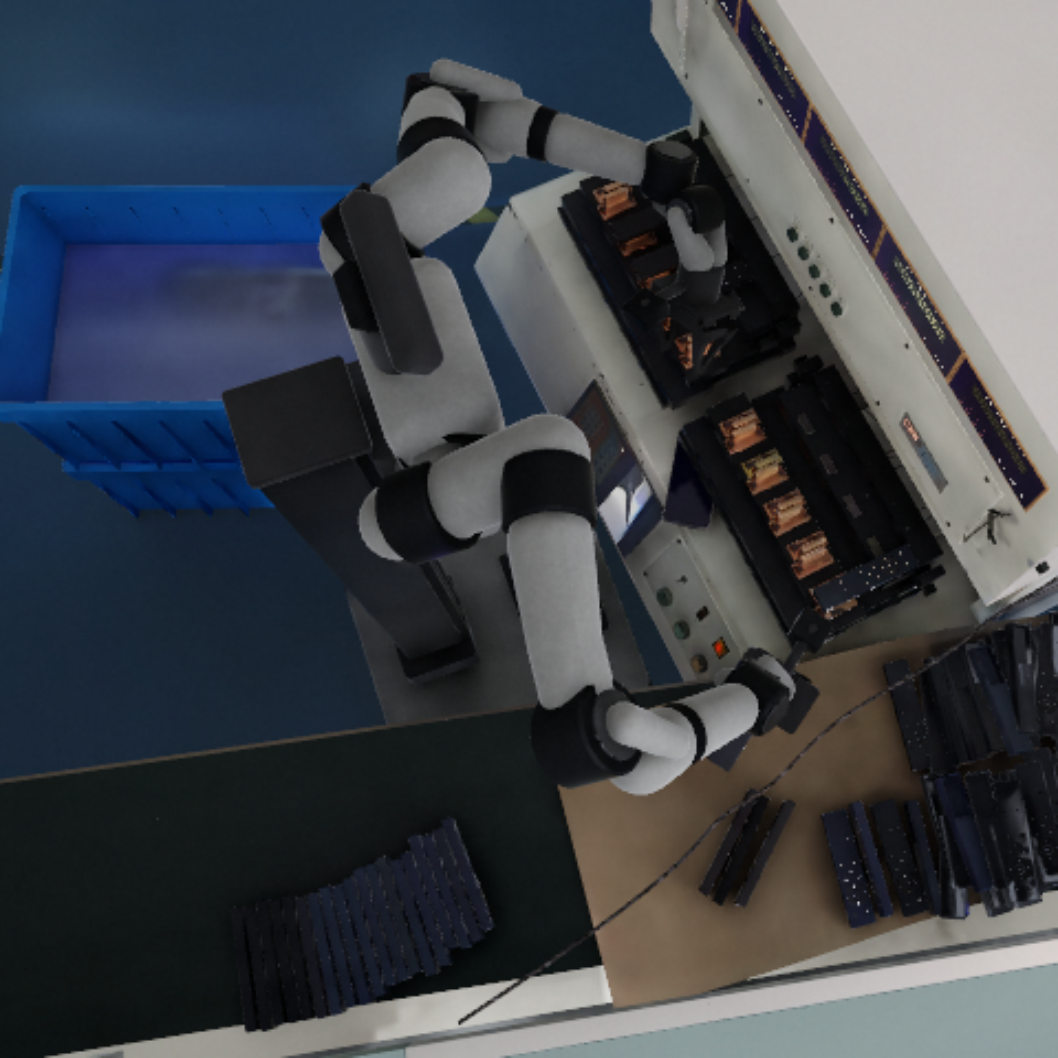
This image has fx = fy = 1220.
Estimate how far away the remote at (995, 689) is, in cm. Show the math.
Real size ≈ 15.5 cm
Opposite edges: (977, 646), (1022, 753)
Apparent size = sqrt((1022 - 977)^2 + (753 - 646)^2) = 116 px
Depth = focal length * real size / apparent size = 1220 * 15.5 / 116 = 163.0 cm
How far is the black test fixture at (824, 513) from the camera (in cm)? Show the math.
Real size ≈ 37.2 cm
Opposite edges: (761, 395), (877, 612)
Apparent size = sqrt((877 - 761)^2 + (612 - 395)^2) = 246 px
Depth = focal length * real size / apparent size = 1220 * 37.2 / 246 = 184.5 cm
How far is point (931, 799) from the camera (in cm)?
162.6
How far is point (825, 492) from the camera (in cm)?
176.8
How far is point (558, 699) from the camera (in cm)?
105.5
